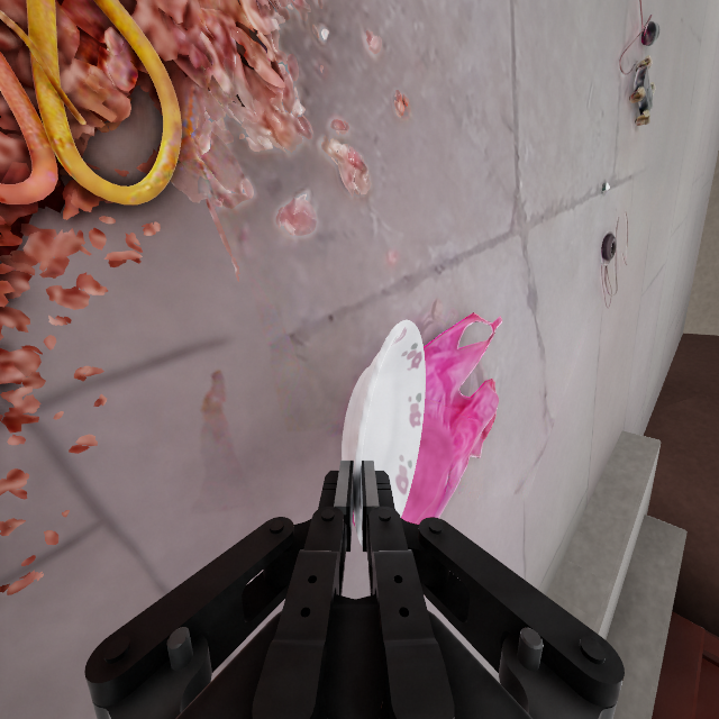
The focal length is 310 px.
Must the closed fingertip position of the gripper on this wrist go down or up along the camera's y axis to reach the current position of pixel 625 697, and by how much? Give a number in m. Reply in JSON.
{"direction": "down", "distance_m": 0.929}

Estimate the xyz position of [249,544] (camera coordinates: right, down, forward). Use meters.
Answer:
(-0.037, 0.062, 0.104)

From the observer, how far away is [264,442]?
23.1 centimetres

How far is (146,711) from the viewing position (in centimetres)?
6.9

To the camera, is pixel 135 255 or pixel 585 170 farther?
pixel 585 170

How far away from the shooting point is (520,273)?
47.1 cm

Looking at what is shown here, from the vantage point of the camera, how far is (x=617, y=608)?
1.09 meters

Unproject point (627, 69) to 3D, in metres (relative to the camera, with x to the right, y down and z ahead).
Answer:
(0.566, -0.614, 0.652)

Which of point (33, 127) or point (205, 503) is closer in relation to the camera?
point (33, 127)

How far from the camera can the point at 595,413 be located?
3.229 ft

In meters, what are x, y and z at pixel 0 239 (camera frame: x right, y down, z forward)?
(-0.148, -0.049, 0.127)

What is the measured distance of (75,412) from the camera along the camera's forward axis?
0.16 meters

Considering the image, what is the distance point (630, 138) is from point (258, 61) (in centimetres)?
98.7

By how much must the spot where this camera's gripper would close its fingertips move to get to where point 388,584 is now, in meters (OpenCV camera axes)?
(0.009, -0.001, -0.071)

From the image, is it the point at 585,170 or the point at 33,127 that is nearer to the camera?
the point at 33,127

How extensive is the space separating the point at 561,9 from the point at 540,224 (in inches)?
10.82

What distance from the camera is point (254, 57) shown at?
18.2cm

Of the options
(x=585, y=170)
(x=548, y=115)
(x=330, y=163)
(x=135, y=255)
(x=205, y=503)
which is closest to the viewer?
(x=135, y=255)

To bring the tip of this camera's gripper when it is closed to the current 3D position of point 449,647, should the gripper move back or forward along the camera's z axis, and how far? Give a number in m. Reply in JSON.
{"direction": "back", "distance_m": 0.080}

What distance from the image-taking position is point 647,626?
103.0 centimetres

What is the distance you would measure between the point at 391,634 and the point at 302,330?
19.3 centimetres

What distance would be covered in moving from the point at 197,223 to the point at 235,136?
0.193ft

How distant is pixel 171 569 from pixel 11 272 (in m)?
0.19

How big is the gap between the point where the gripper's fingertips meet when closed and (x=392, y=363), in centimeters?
10.5

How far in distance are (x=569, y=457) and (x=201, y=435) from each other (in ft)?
3.15

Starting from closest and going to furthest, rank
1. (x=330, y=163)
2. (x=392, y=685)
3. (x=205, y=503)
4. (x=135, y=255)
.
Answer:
(x=392, y=685)
(x=135, y=255)
(x=205, y=503)
(x=330, y=163)

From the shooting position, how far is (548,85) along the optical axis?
1.431 ft
